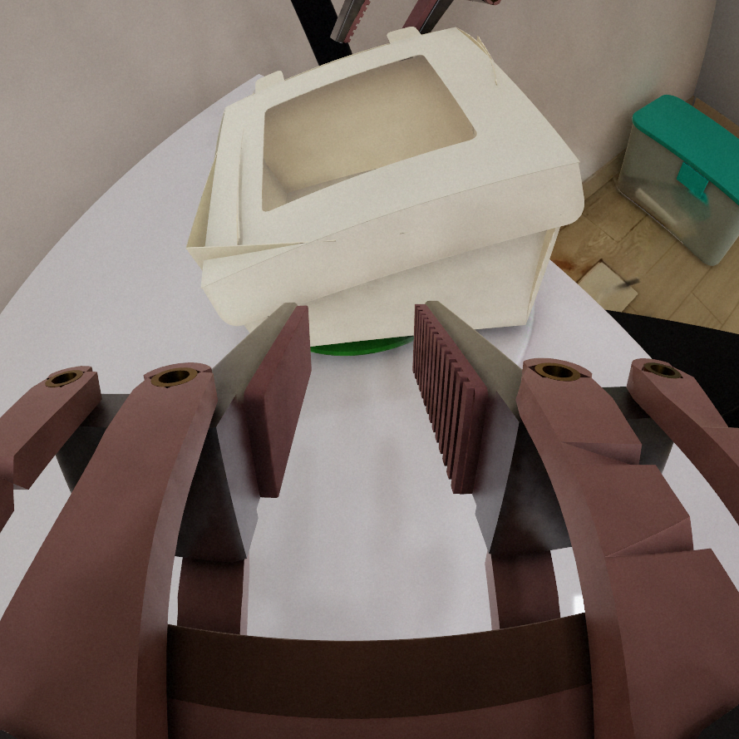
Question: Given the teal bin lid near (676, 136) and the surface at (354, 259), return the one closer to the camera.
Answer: The surface at (354, 259) is nearer.

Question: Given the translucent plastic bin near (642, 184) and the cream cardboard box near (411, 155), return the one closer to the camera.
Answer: The cream cardboard box is nearer.

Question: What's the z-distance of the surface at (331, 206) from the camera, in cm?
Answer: Approximately 11.9 cm.

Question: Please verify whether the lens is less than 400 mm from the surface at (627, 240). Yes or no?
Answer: No.

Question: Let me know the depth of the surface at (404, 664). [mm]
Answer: Looks like 18 mm.

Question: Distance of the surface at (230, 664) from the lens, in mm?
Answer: Depth: 18 mm.

